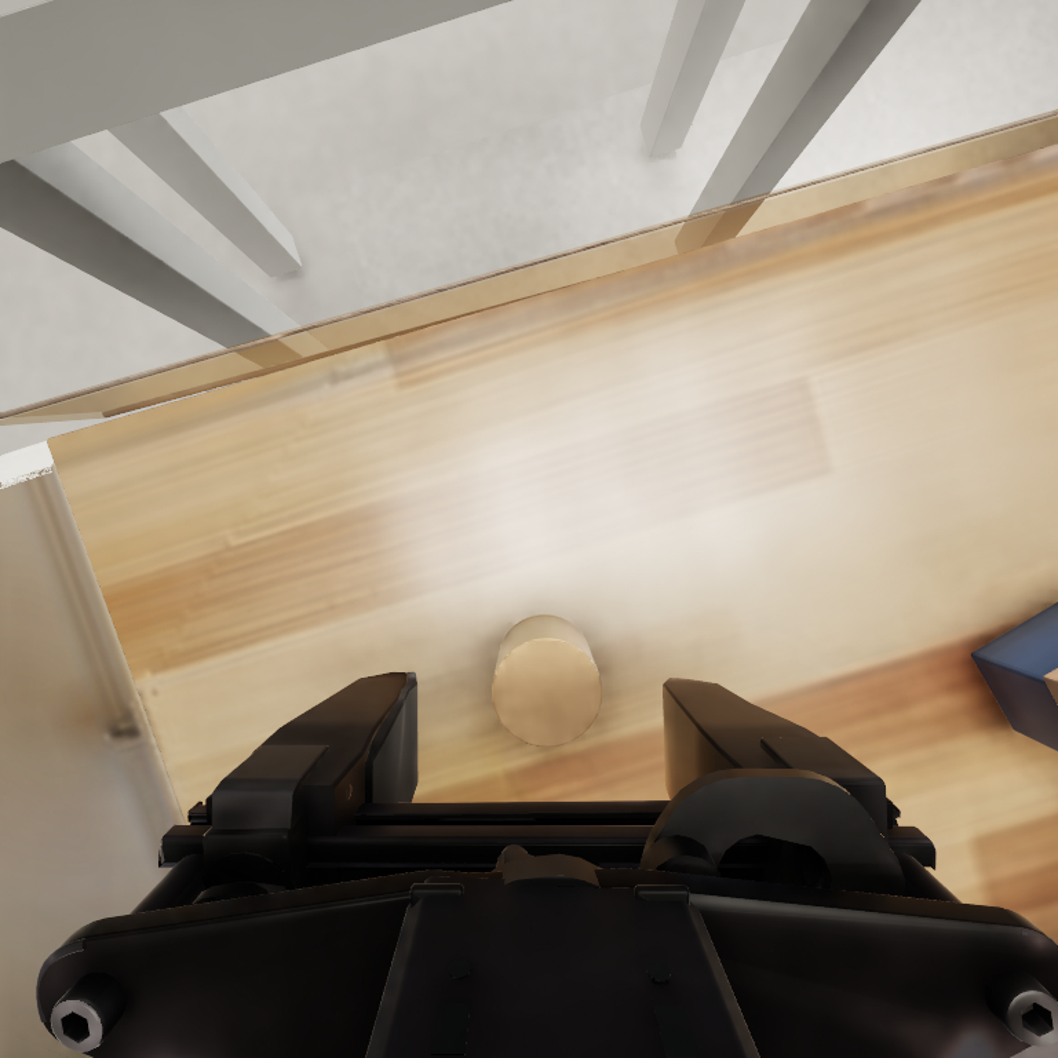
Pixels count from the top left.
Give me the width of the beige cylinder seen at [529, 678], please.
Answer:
2.7 centimetres
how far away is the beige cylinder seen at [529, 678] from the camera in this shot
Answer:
14.5 centimetres
